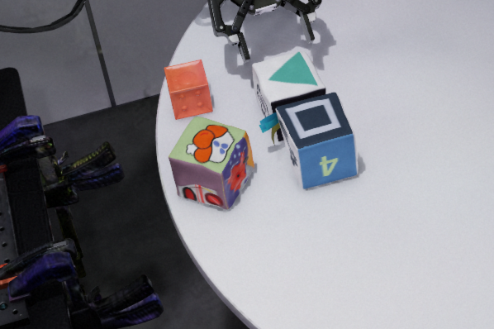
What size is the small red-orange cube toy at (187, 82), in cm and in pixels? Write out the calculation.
Physical size ≈ 7.3 cm
Endpoints: (183, 63), (194, 115)
Apparent size = √((194 − 183)² + (115 − 63)²) = 53 px
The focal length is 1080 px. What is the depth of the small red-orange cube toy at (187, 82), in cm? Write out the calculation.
Distance = focal length × physical size ÷ apparent size = 1080 × 7.3 ÷ 53 = 148.8 cm
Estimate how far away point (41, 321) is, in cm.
121.7
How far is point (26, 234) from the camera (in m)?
1.315
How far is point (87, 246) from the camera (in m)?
2.282
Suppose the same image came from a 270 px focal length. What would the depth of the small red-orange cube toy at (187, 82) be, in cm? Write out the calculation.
Distance = focal length × physical size ÷ apparent size = 270 × 7.3 ÷ 53 = 37.2 cm
